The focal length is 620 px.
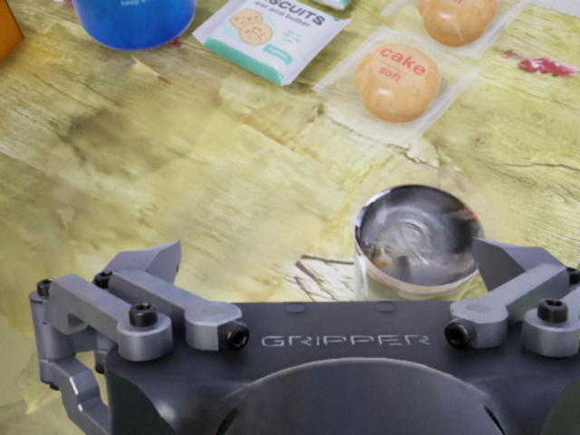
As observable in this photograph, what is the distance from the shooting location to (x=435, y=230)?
1.199 feet

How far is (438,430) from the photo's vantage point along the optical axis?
75 mm

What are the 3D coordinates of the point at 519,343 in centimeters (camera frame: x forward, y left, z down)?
(12.1, -4.5, 2.4)

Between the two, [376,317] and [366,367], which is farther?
[376,317]

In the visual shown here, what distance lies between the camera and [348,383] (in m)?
0.08

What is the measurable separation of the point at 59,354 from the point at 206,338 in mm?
54

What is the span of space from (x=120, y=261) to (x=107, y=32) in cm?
38.9

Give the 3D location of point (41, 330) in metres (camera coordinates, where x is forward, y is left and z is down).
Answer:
(0.150, 0.060, 0.027)

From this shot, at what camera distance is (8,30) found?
527 mm

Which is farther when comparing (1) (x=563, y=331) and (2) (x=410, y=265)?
(2) (x=410, y=265)

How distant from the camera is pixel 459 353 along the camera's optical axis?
0.383 feet

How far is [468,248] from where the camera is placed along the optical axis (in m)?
0.35

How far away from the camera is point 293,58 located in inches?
19.44

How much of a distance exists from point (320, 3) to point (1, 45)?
0.28 m

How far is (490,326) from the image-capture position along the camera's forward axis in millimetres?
116

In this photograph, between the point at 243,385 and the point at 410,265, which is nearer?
the point at 243,385

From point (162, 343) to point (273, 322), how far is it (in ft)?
0.09
